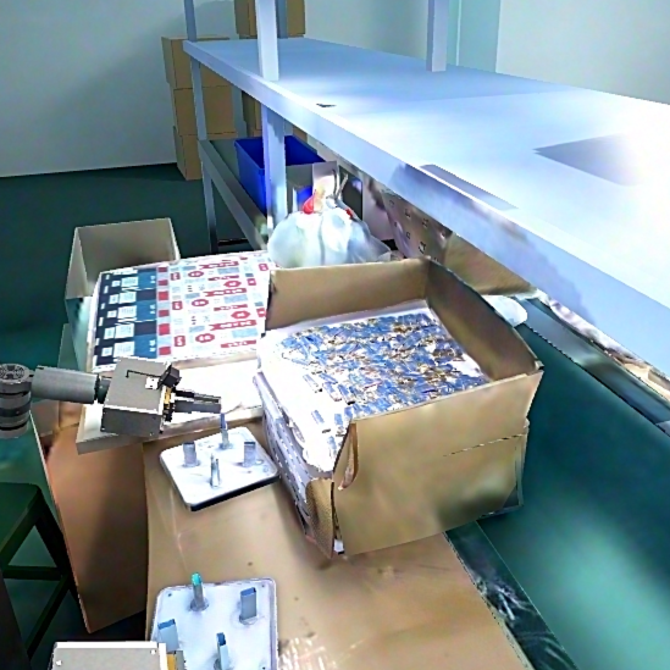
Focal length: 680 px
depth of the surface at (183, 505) It's roughly 1008 mm from the lens.
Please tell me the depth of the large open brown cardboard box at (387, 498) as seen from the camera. 875 mm from the camera.
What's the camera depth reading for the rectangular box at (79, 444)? I'd say 1117 mm.
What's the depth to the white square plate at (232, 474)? The depth is 1047 mm.
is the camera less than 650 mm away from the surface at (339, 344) No.
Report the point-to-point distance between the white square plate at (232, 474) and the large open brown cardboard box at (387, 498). Straight line: 283 mm.
